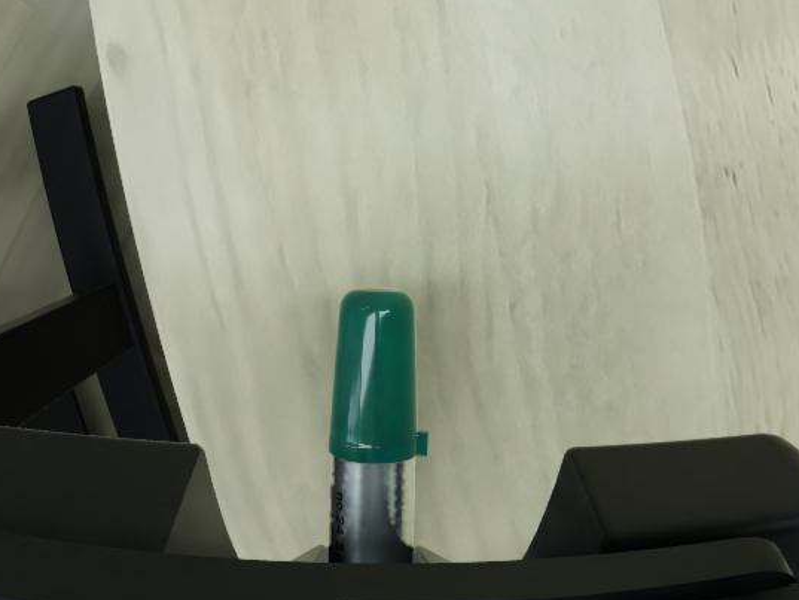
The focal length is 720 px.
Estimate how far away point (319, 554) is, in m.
0.129
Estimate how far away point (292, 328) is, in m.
0.172
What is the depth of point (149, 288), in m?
0.172
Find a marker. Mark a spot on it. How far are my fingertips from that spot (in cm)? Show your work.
Where the fingertips would meet: at (365, 561), depth ~ 14.8 cm
Marker: at (383, 499), depth ~ 13.4 cm
Forward = object depth - fingertip depth = 13.4 - 14.8 = -1.4 cm
Right of the fingertips ~ 0.5 cm
Down from the fingertips ~ -2.1 cm
Total distance = sqrt(forward**2 + right**2 + down**2) = sqrt((-1.4)**2 + 0.5**2 + (-2.1)**2) = 2.6 cm
